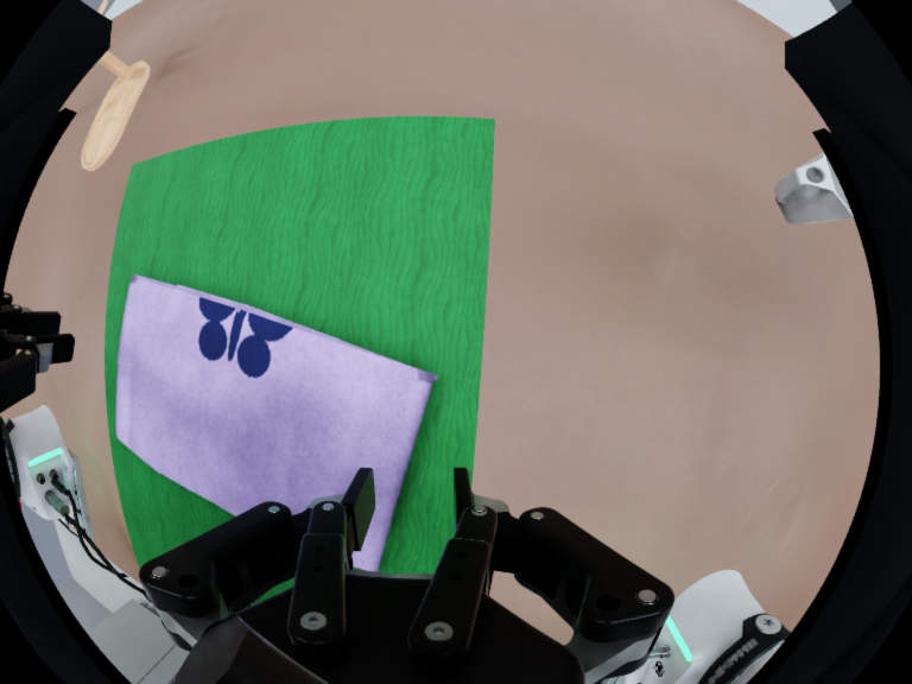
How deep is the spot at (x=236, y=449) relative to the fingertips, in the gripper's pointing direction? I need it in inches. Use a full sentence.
To be level with the spot at (x=236, y=449), the gripper must still advance 2.5 inches.
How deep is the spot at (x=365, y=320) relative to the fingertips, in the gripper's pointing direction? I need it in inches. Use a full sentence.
To be level with the spot at (x=365, y=320), the gripper must still advance 3.0 inches.
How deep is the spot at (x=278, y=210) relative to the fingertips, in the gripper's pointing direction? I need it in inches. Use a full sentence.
To be level with the spot at (x=278, y=210), the gripper must still advance 3.3 inches.
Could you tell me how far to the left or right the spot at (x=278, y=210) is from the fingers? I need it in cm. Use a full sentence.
To line the gripper up with the spot at (x=278, y=210), it needs to move 10.5 centimeters to the left.
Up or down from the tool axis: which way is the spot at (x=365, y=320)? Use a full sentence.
In the gripper's frame, the vertical direction toward the spot at (x=365, y=320) is up.
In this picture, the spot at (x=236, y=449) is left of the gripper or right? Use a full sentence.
To center on the spot at (x=236, y=449), the arm must translate left.
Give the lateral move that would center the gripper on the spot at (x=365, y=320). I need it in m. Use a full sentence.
In the left-right direction, the spot at (x=365, y=320) is displaced from the claw by 0.036 meters to the left.
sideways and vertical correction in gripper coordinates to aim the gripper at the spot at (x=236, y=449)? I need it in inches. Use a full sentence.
To center the spot at (x=236, y=449) on the tool axis, the gripper moves 5.3 inches to the left and 0.5 inches down.
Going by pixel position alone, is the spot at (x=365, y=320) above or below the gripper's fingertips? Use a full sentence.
In the 2D image, the spot at (x=365, y=320) is above the gripper's fingertips.
